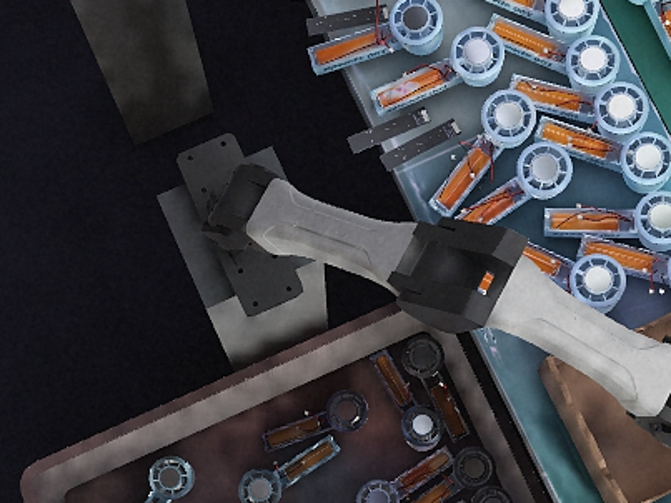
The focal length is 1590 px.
I want to know how far the blue fan housing seen at (467, 50) is from the camera.
A: 1.74 m
B: 3.52 m
=> A
Are the camera and pixel (583, 245) separated by more than 1.2 m?
A: No
B: Yes
=> B
What's the distance to pixel (548, 305) from the camera position?
A: 0.68 m
B: 1.40 m
=> B
Does pixel (442, 367) appear closer to the camera than pixel (57, 40) in this picture?
A: Yes
B: No
=> A
Depth-wise, pixel (548, 298) or pixel (505, 478): which comes first?
A: pixel (505, 478)
B: pixel (548, 298)
=> B
Along the viewing direction, how far away is pixel (350, 487)?
A: 0.58 m
B: 1.14 m
C: 0.30 m
D: 2.22 m
=> D
What is the true 3D distance from pixel (442, 367) to the blue fan housing seen at (467, 50)?
A: 0.65 m
B: 1.06 m
=> A
